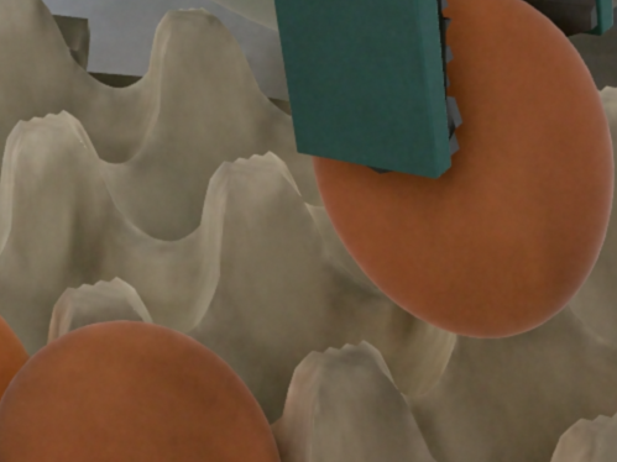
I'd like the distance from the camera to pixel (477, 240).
47.7 cm

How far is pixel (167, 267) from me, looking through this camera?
60.0 cm

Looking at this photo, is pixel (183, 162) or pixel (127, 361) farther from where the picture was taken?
pixel (183, 162)

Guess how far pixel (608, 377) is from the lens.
55.0 cm

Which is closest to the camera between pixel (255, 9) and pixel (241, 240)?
pixel (241, 240)

